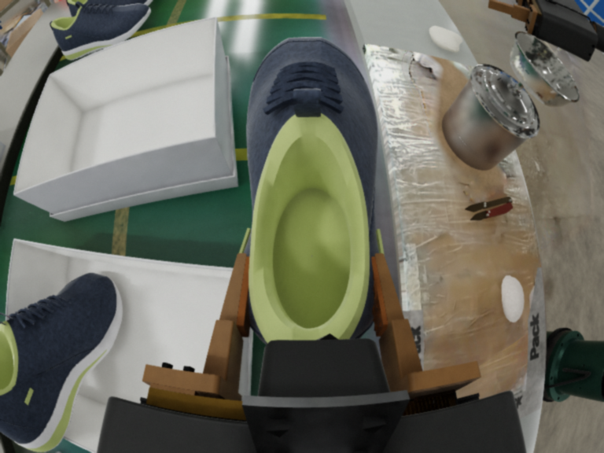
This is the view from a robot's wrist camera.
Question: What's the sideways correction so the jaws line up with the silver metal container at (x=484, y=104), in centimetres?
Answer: Maybe 22.2 cm right.

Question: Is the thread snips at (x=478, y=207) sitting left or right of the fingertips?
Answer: Right, that's it.

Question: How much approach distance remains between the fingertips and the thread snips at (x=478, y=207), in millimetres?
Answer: Close to 183 mm.

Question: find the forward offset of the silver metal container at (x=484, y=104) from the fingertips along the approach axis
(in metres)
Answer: 0.222 m from the fingertips.

